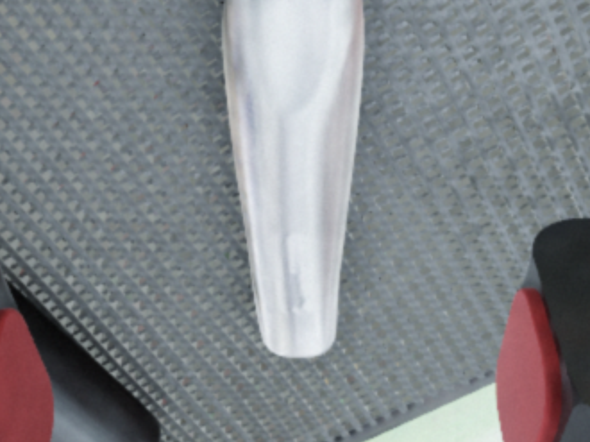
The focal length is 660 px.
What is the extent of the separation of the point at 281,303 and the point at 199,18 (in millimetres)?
87

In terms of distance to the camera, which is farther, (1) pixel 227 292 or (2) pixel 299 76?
(1) pixel 227 292

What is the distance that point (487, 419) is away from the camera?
1.176 feet

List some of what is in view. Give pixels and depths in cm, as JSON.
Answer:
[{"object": "silver trimmer", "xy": [315, 83], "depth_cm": 16.0}]

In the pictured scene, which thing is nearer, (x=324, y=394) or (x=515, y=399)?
(x=515, y=399)

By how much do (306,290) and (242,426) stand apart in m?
0.094

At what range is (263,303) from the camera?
0.665 feet

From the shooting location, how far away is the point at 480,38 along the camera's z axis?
0.636 ft

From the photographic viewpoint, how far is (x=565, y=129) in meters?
0.207

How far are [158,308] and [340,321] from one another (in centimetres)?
6.6

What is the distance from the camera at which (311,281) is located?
196 mm

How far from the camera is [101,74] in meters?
0.194

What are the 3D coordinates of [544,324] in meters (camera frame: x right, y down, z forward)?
(0.043, 0.018, 0.114)

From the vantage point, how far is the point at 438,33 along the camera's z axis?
7.59 inches

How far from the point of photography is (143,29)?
0.619 ft

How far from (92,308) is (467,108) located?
0.145 meters

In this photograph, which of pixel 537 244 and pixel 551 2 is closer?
pixel 537 244

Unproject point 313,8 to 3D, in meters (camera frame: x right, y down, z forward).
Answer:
(0.004, -0.049, 0.153)
